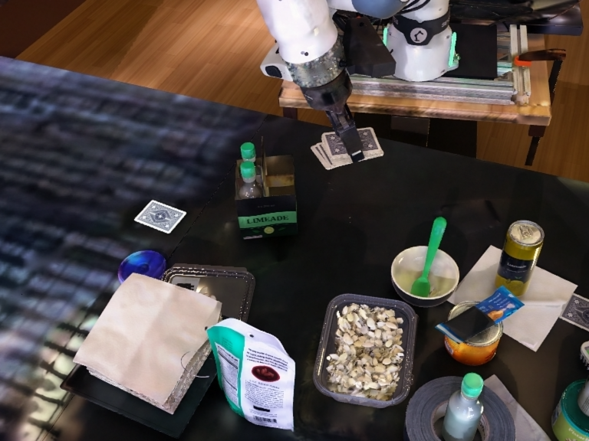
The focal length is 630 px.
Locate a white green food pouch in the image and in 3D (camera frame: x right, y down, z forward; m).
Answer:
(250, 354), at (-0.062, 0.187, 0.883)

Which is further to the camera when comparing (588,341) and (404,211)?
(404,211)

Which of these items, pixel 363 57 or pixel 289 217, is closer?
pixel 363 57

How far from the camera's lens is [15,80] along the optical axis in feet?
5.42

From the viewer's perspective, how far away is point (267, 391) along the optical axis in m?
0.91

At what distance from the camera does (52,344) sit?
3.595 ft

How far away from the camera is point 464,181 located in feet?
4.28

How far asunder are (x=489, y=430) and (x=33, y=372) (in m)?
0.73

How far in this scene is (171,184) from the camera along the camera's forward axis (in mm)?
1350

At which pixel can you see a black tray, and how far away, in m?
(127, 401), 0.971 m

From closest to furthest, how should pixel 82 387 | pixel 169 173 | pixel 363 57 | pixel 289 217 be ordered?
pixel 363 57 → pixel 82 387 → pixel 289 217 → pixel 169 173

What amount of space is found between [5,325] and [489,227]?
91.2cm

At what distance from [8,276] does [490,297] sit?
88.1 cm

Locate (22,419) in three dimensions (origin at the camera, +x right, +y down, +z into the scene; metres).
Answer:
(-0.432, 0.316, 1.004)

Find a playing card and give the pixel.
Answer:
(163, 215)

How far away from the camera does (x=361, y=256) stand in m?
1.19

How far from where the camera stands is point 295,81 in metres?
0.92

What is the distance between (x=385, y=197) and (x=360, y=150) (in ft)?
0.93

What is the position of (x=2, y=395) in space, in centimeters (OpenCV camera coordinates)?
(-47.8, 28.7, 103.4)

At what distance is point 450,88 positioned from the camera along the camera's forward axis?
1386 millimetres
